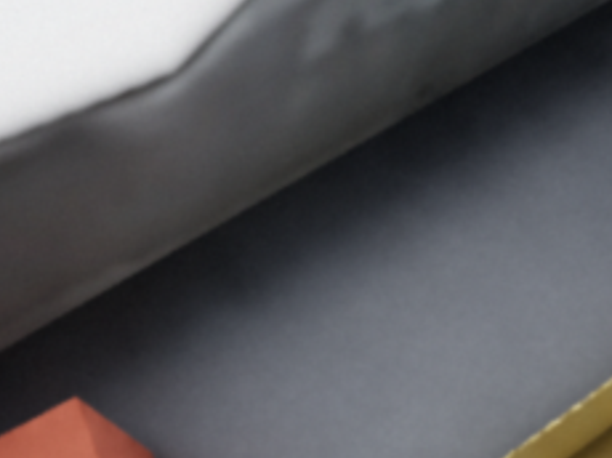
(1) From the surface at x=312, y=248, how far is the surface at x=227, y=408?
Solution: 9 cm.
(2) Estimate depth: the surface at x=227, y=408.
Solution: 28 cm.
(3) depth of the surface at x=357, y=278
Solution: 31 cm.
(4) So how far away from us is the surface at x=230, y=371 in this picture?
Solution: 29 cm.
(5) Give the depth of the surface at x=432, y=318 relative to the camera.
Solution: 28 cm.
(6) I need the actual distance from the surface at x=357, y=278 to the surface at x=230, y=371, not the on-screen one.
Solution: 7 cm.
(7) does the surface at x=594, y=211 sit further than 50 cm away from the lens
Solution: No.
